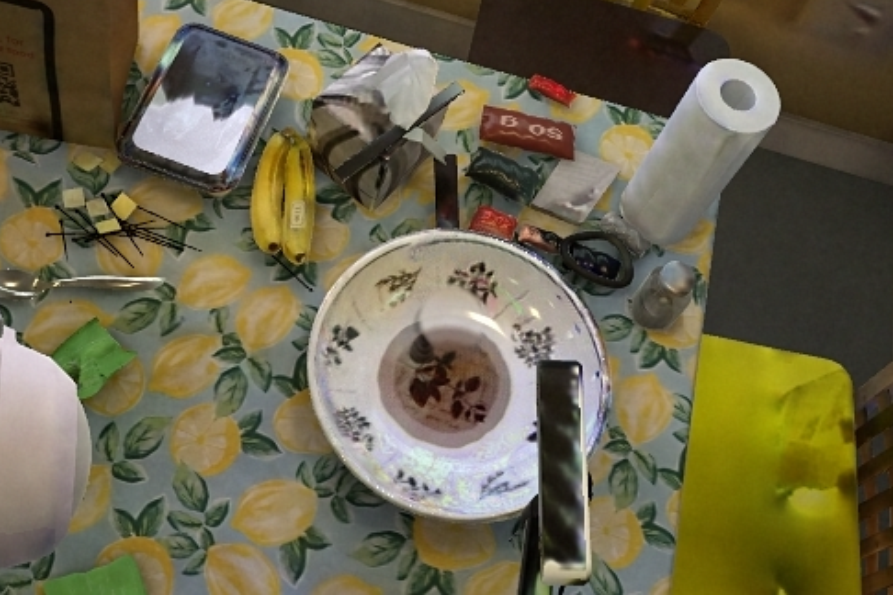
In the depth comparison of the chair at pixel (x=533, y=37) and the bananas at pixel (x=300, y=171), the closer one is the bananas.
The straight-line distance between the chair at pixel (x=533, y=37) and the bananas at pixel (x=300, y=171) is 0.7 m.
